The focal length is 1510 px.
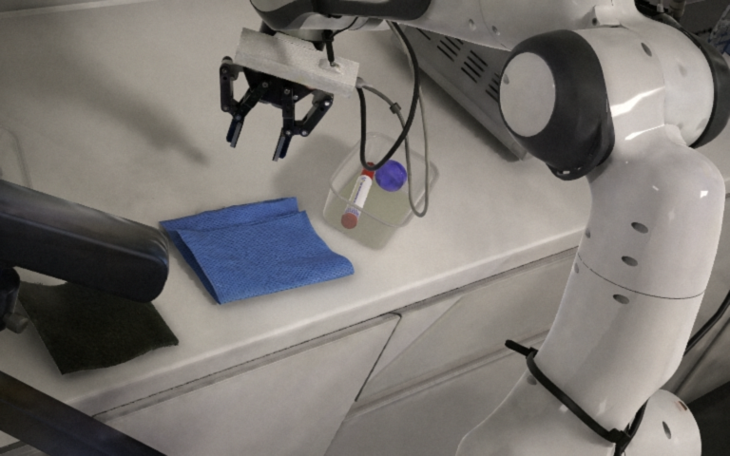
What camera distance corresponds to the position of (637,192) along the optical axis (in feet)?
3.926

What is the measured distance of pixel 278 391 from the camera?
1.758m

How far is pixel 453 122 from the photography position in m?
2.121

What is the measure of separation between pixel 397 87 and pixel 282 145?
41.7 centimetres

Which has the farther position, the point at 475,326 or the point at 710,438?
the point at 710,438

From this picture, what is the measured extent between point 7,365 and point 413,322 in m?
0.593

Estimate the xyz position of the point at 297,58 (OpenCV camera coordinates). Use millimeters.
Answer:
(-72, -180, 1602)

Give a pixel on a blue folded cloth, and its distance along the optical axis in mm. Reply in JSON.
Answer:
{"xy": [268, 235], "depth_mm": 1752}

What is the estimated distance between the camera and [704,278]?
1.228 meters

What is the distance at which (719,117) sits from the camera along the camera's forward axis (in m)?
1.275

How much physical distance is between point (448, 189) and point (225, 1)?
43.0cm

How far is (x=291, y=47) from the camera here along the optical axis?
1.608 metres

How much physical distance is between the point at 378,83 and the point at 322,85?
0.520 m

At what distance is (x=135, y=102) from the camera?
1.860m

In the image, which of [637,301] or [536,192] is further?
[536,192]

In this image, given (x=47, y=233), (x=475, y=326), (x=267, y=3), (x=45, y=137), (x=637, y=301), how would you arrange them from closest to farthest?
1. (x=47, y=233)
2. (x=637, y=301)
3. (x=267, y=3)
4. (x=45, y=137)
5. (x=475, y=326)

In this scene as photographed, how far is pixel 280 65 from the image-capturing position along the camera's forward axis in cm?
159.4

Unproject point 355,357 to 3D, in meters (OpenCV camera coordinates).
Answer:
(-0.011, 0.158, 1.840)
